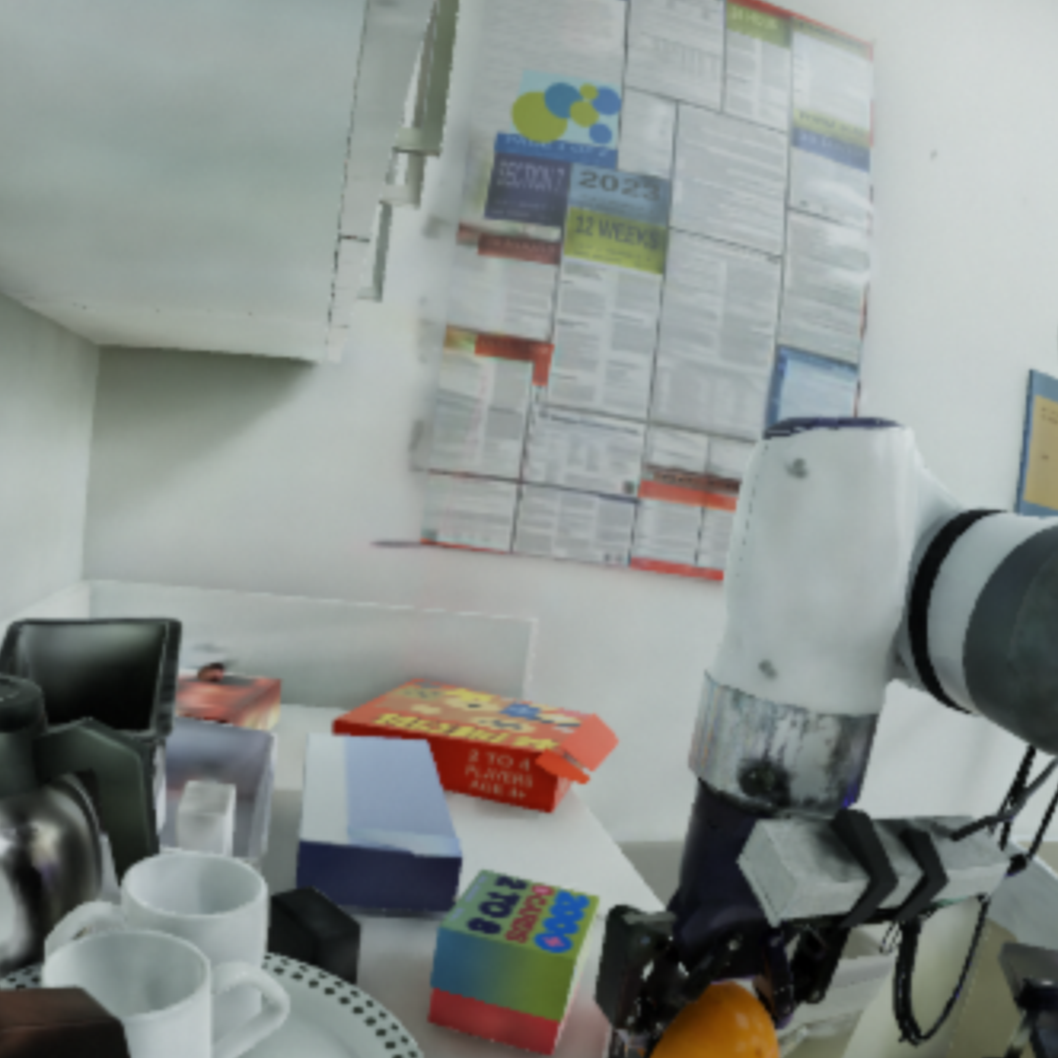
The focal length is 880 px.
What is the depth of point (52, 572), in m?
1.024
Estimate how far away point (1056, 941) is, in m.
1.216
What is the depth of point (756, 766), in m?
0.363
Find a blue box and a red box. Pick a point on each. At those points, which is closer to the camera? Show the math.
Blue box: pixel (390, 842), depth ~ 65.1 cm
Red box: pixel (460, 724), depth ~ 101.1 cm
Compare the depths: 65.1 < 101.1
Closer: blue box
